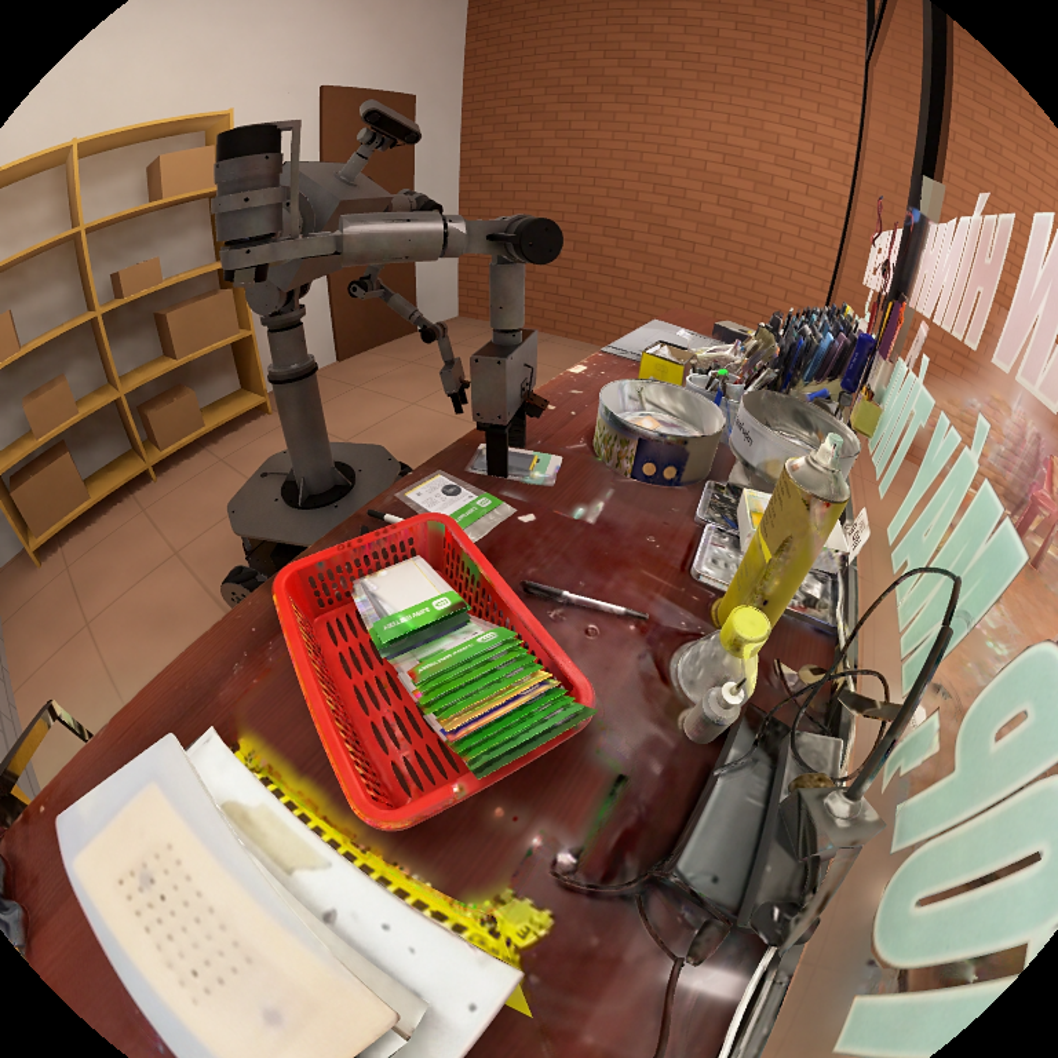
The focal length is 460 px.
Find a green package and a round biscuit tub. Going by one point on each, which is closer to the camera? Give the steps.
Green package: at (455, 650), depth ~ 36.1 cm
Round biscuit tub: at (633, 462), depth ~ 65.1 cm
Compare the depths: 36.1 < 65.1
Answer: green package
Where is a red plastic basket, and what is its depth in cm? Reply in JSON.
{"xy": [444, 794], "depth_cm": 26.4}
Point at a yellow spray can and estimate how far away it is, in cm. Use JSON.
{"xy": [814, 482], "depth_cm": 32.5}
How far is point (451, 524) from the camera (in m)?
0.464
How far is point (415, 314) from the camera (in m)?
1.349
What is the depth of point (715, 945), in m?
0.203
